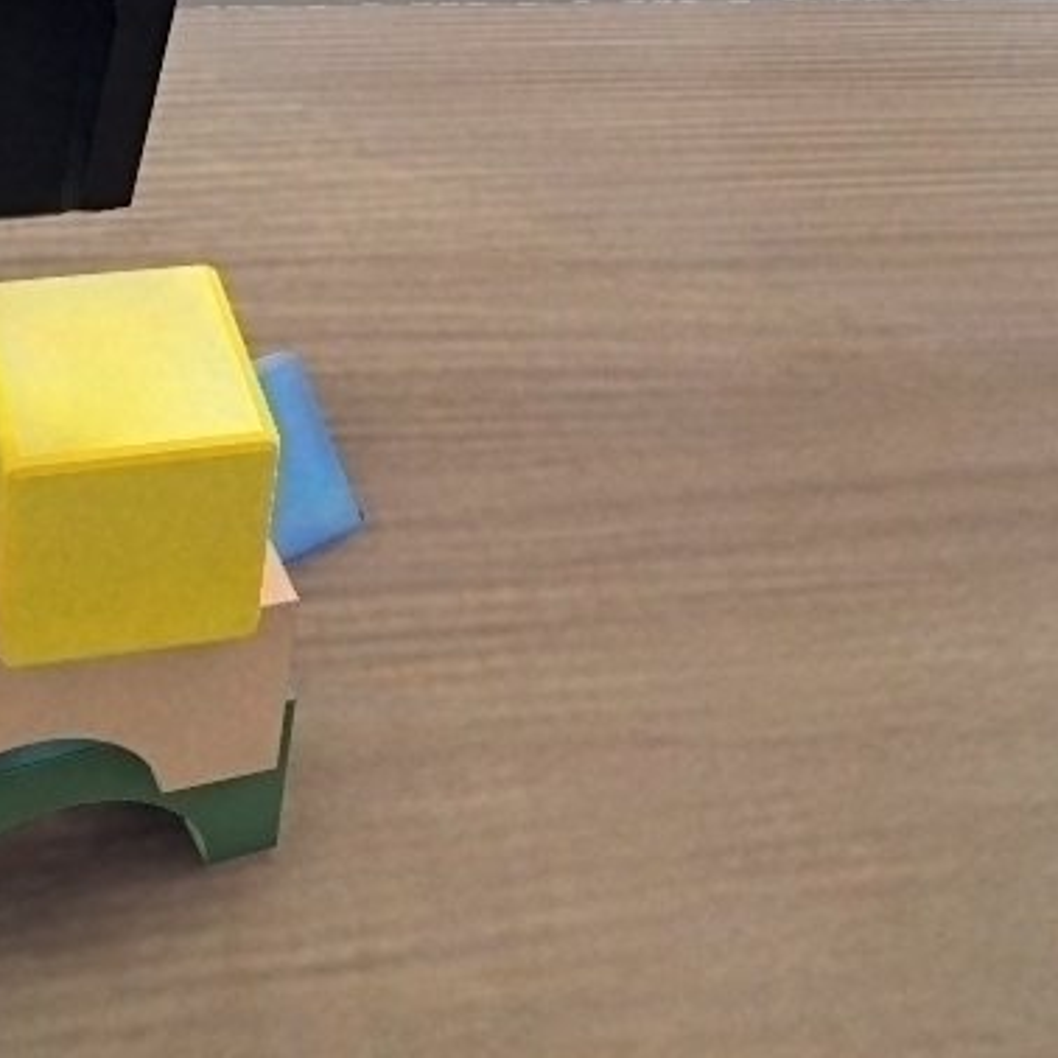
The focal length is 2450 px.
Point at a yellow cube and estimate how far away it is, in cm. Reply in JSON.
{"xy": [104, 535], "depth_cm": 25.1}
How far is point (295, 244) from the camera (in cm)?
42.0
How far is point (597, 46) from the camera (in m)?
0.48
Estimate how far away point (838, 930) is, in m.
0.33
